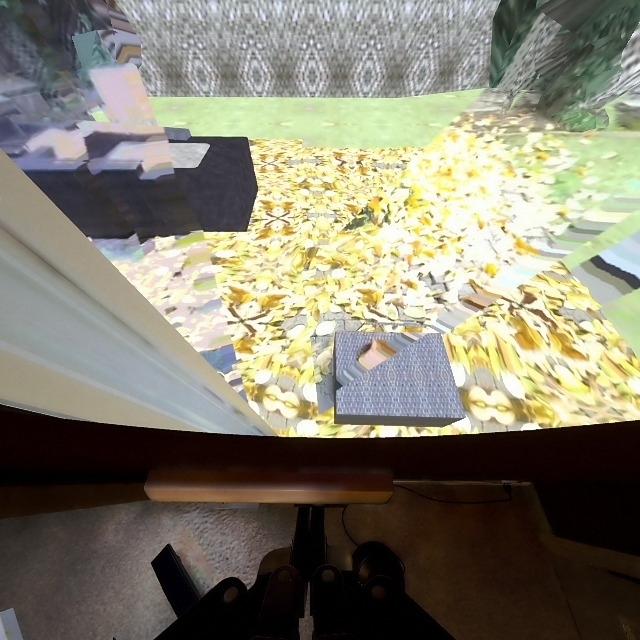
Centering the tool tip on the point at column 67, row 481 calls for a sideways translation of 152 millimetres left.
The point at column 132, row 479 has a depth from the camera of 201 millimetres.
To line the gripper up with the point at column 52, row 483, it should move 152 millimetres left and 18 millimetres up.
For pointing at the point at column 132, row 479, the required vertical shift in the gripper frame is down.
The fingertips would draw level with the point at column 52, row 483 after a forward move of 5 millimetres.
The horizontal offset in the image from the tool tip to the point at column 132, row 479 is 152 millimetres left.
